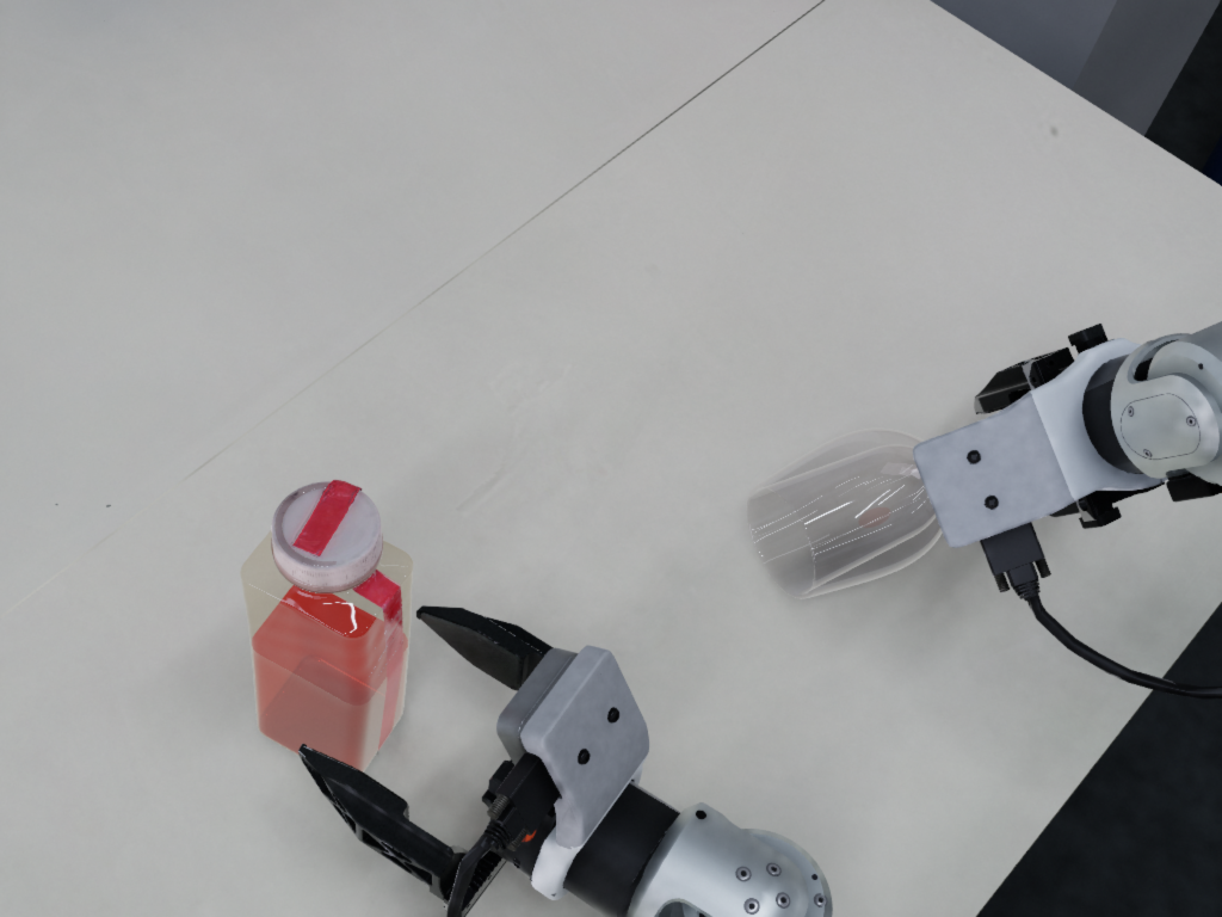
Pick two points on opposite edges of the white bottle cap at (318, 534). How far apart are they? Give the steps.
Actual size: about 3.9 cm
Opposite edges: (272, 540), (381, 527)
Apparent size = sqrt((381 - 272)^2 + (540 - 527)^2) = 110 px
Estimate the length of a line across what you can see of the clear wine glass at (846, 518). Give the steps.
Actual size: about 6.6 cm
Opposite edges: (822, 444), (867, 581)
Apparent size = sqrt((867 - 822)^2 + (581 - 444)^2) = 144 px
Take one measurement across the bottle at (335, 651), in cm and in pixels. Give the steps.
Actual size: about 6.2 cm
Opposite edges: (250, 649), (409, 654)
Apparent size = sqrt((409 - 250)^2 + (654 - 649)^2) = 159 px
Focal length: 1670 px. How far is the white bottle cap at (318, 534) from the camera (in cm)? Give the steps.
Depth = focal length * actual size / apparent size = 1670 * 3.9 / 110 = 59.2 cm
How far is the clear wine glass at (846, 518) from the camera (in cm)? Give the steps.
Depth = focal length * actual size / apparent size = 1670 * 6.6 / 144 = 76.5 cm
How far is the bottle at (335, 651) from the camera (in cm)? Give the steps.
Depth = focal length * actual size / apparent size = 1670 * 6.2 / 159 = 65.1 cm
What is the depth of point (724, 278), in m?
0.90
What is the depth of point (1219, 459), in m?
0.62
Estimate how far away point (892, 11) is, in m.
1.04
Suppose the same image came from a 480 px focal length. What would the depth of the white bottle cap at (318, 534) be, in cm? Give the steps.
Depth = focal length * actual size / apparent size = 480 * 3.9 / 110 = 17.0 cm
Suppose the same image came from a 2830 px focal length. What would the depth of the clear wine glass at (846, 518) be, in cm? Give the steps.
Depth = focal length * actual size / apparent size = 2830 * 6.6 / 144 = 129.7 cm
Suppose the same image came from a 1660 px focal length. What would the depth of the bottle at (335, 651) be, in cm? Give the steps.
Depth = focal length * actual size / apparent size = 1660 * 6.2 / 159 = 64.7 cm
